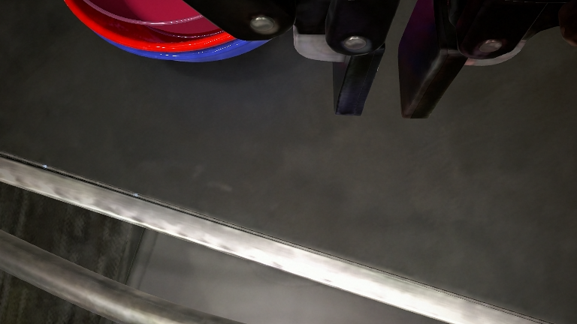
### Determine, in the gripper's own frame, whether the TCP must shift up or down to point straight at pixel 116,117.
The gripper should go up.

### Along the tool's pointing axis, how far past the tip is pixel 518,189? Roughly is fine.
Still 0.12 m.

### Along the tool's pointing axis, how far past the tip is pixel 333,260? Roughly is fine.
Still 0.18 m.

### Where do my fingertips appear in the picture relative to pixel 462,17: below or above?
The fingertips appear below pixel 462,17 in the picture.

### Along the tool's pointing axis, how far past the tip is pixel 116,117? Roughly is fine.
Still 0.16 m.

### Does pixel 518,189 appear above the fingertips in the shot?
No.

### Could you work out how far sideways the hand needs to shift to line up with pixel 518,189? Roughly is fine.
Should be 0.08 m to the right.

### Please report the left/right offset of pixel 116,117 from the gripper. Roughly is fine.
Approximately 0.11 m to the left.

